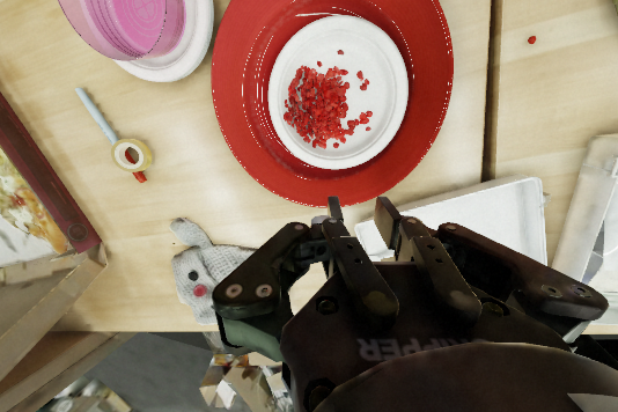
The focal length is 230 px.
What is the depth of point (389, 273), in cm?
8.9
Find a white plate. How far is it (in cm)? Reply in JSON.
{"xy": [360, 50], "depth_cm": 24.0}
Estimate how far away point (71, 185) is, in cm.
38.1
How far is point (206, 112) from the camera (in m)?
0.299
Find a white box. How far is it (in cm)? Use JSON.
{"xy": [571, 259], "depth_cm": 27.2}
